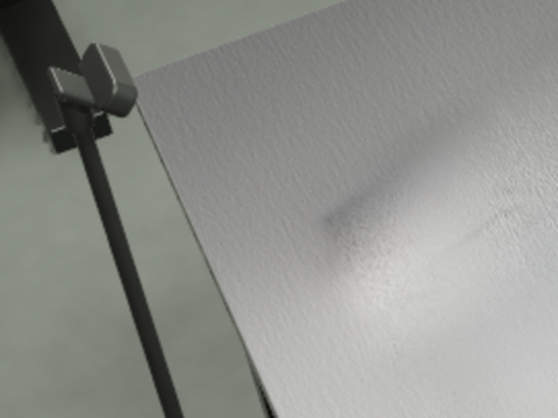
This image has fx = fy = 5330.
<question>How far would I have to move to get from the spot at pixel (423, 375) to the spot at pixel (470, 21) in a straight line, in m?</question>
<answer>0.5m</answer>
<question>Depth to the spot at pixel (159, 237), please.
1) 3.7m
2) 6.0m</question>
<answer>2</answer>
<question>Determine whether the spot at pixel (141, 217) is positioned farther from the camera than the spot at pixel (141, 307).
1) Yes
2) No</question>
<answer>1</answer>
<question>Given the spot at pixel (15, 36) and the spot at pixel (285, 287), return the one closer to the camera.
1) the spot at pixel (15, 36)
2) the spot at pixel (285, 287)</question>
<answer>2</answer>
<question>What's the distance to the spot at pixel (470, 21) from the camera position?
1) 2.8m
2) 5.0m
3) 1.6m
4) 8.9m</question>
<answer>2</answer>
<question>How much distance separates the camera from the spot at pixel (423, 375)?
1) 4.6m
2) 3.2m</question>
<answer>1</answer>
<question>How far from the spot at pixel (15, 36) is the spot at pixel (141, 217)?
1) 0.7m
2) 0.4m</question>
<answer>2</answer>
